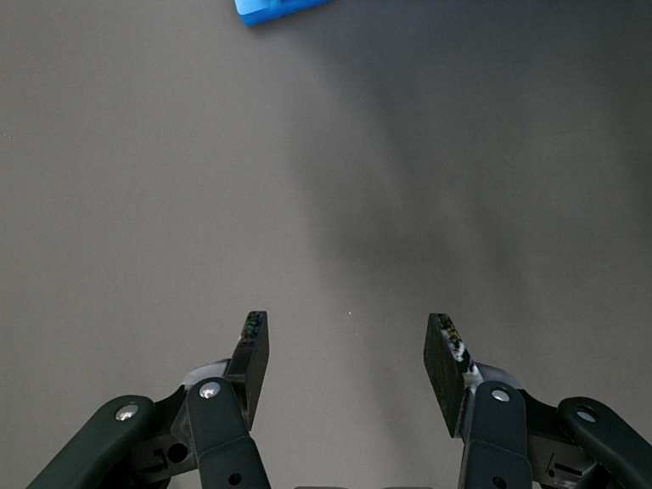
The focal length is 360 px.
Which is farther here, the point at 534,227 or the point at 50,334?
the point at 50,334

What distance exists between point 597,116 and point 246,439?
266 mm

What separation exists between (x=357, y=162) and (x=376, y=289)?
0.282ft

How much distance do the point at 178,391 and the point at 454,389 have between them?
0.081 metres

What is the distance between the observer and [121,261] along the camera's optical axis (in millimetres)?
258

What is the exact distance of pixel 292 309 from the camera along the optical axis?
247mm

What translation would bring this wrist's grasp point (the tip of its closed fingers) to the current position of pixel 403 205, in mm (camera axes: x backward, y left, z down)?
(-92, -44, -57)

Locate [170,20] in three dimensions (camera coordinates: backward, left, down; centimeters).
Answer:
(-24.8, 10.8, -15.5)

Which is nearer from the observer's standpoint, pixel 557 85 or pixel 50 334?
pixel 557 85

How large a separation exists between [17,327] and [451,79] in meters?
0.356

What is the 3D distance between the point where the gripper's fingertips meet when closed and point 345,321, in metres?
0.101

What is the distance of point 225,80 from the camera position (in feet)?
0.806

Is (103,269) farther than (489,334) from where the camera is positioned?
Yes

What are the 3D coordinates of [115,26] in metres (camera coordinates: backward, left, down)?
(-0.252, 0.148, -0.153)

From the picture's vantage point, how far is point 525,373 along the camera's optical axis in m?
0.233

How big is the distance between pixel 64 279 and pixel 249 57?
0.208m

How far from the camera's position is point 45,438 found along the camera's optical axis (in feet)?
0.882

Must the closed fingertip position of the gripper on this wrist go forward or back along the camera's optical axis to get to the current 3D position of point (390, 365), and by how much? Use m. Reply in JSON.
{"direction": "forward", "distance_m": 0.097}

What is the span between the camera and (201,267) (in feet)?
0.827

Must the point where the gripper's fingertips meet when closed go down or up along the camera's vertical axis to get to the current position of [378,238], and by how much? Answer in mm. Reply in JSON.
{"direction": "up", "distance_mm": 36}

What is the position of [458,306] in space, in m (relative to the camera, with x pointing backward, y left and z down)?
(-0.236, -0.087, 0.041)

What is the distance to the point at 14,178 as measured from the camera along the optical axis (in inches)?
10.39

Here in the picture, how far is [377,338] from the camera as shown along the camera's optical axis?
0.242 m

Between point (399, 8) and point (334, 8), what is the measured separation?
0.043 meters

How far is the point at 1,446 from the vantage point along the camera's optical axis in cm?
27.3
